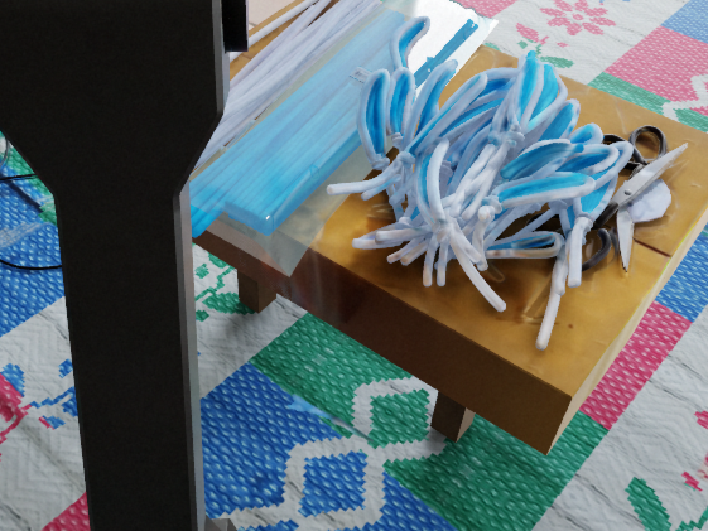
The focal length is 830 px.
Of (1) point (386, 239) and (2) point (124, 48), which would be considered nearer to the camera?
(2) point (124, 48)

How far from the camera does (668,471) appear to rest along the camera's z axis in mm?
744

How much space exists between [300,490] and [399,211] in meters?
0.28

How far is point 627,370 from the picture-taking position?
0.82m

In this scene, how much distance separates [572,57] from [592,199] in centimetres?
70.3

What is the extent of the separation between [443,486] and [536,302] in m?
0.25

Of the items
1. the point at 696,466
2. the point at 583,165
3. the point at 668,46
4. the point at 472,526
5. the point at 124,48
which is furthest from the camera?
the point at 668,46

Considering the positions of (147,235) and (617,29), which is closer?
(147,235)

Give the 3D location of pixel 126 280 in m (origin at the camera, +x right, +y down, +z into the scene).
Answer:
(-0.073, 0.005, 0.264)

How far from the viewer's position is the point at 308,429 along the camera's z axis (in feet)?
2.48

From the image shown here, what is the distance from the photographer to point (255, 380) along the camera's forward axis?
0.79 m

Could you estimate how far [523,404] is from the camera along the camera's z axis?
0.52m

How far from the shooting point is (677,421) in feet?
2.56

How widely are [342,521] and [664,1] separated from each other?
102.7 centimetres

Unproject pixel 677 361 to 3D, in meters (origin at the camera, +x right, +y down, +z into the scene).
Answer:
(0.318, 0.094, 0.828)

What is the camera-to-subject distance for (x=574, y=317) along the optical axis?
1.736 ft

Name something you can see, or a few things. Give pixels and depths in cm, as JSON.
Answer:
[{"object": "paper scrap", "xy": [653, 203], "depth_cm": 59.5}]

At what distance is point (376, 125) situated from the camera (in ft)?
1.97
